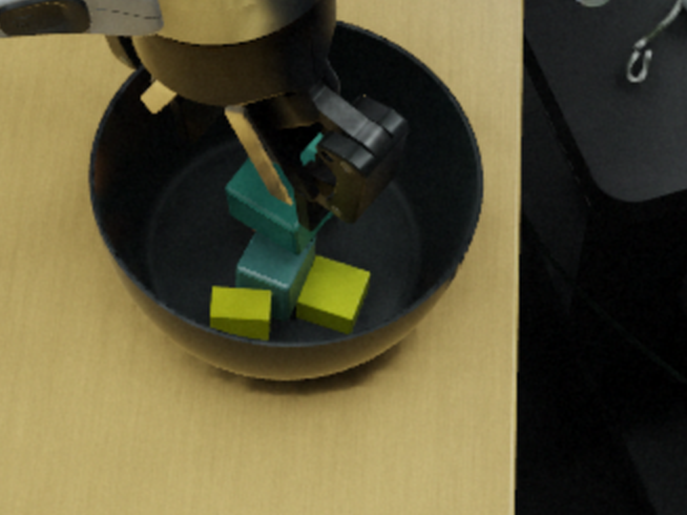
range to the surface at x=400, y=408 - 0.91 m
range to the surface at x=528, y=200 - 2.04 m
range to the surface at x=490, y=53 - 1.01 m
